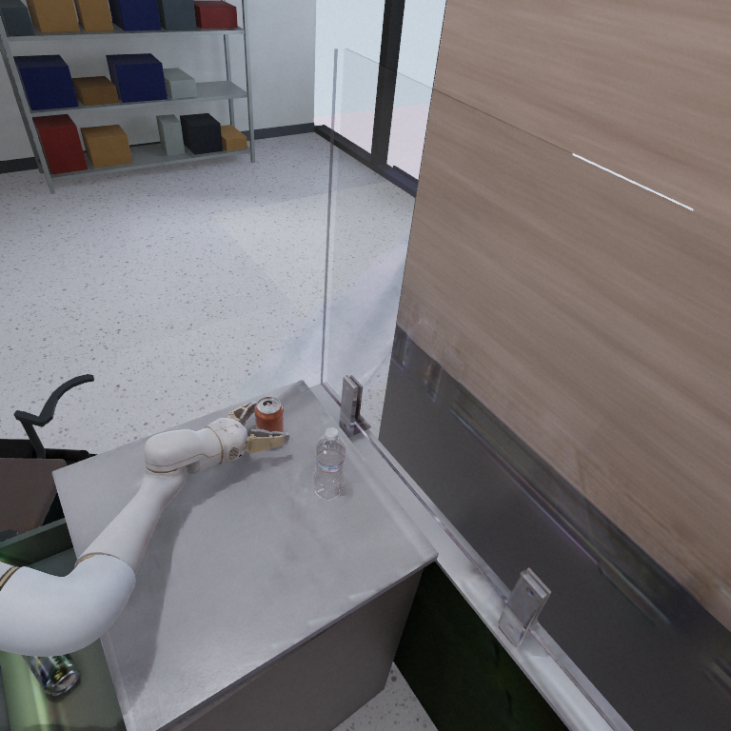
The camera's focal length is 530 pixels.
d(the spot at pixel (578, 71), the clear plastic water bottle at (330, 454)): 33.9 inches
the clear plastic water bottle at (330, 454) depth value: 42.2 inches
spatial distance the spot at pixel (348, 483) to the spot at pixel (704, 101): 38.0 inches
